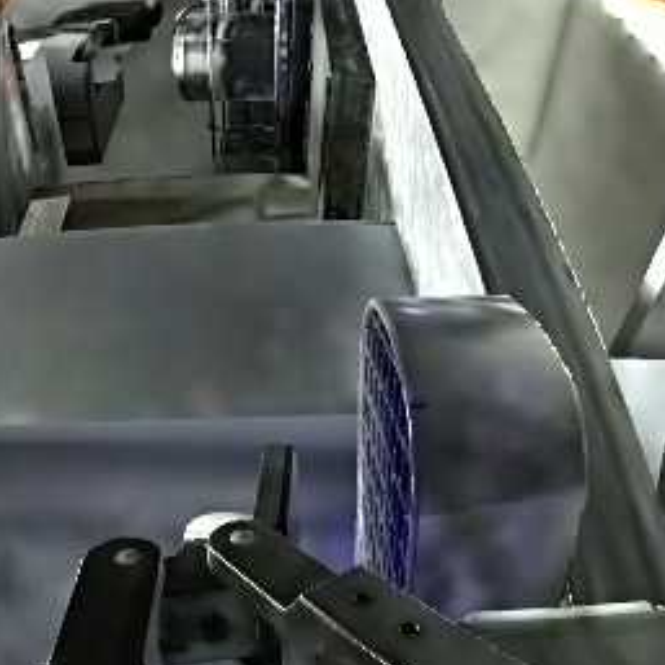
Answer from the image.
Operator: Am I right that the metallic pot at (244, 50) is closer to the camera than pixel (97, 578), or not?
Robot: no
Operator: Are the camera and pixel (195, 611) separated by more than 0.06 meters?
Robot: yes
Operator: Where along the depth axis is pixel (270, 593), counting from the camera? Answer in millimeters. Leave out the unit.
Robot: 96
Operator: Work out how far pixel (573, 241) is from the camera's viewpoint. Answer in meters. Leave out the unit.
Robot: 0.590
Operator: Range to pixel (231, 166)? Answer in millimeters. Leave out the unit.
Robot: 1327
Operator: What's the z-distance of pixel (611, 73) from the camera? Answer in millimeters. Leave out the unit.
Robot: 502
